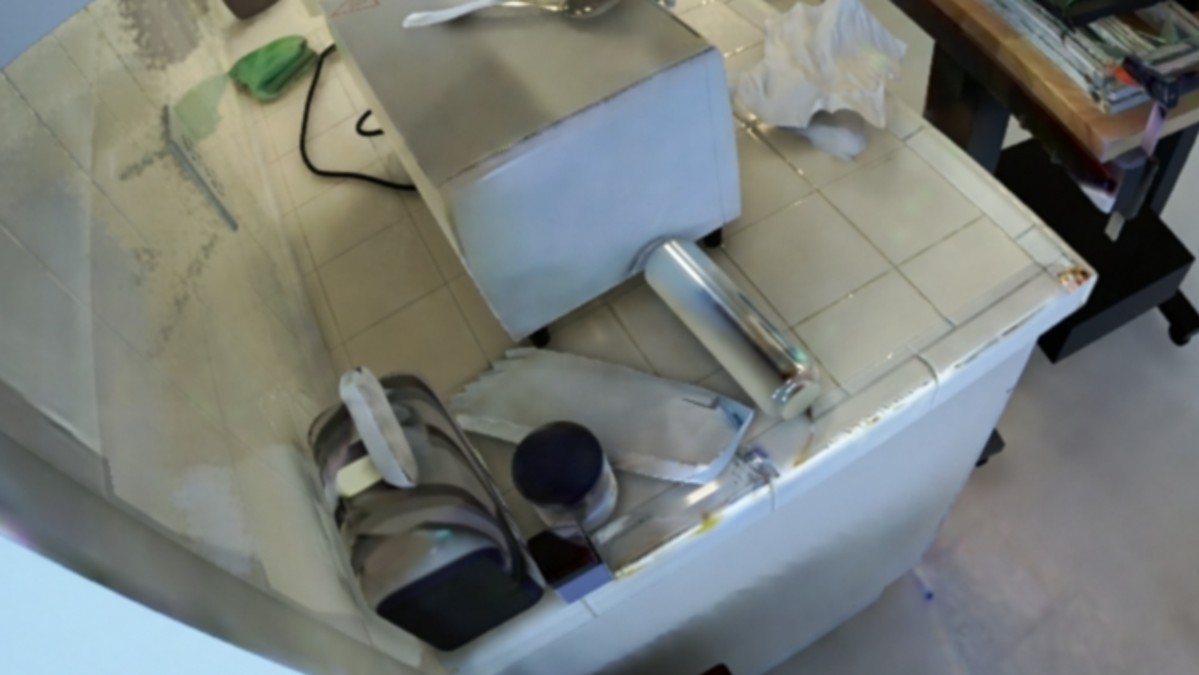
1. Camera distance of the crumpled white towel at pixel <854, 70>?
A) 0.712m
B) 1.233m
A
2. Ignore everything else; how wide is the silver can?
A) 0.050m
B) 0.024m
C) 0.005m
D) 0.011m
A
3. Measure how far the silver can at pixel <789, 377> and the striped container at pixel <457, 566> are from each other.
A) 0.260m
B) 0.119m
A
